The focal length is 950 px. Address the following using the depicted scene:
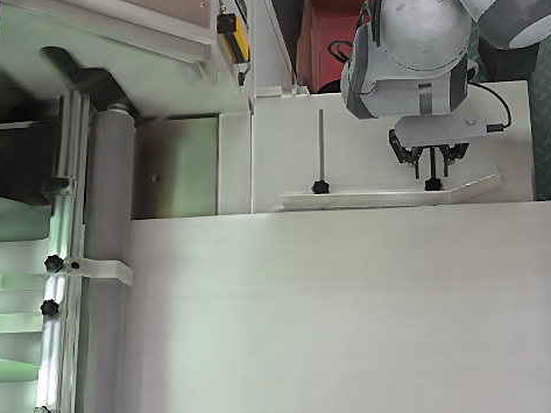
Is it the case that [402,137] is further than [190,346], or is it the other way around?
[190,346]

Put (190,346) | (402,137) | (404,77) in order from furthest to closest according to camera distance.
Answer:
(190,346)
(402,137)
(404,77)

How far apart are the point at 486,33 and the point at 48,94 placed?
37.69 inches

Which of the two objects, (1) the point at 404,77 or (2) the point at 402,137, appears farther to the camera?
(2) the point at 402,137

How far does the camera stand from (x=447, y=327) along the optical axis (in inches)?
61.45

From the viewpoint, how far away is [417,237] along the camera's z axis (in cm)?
162.2

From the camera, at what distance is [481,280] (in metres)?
1.578

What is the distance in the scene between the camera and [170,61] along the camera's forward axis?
159.1 cm

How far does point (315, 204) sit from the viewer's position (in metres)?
1.670

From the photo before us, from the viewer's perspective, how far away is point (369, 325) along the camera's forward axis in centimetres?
158.4

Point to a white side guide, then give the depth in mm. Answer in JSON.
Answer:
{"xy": [360, 198], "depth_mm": 1634}

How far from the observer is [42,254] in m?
1.730

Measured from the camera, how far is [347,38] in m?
2.572

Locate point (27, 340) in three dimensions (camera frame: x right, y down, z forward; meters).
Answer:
(-0.434, 0.235, 1.680)

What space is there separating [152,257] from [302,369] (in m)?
0.339

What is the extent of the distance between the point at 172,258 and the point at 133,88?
1.004ft

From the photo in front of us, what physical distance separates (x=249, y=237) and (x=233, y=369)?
0.234 meters

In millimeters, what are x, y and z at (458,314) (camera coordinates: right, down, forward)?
(306, 181, 1565)
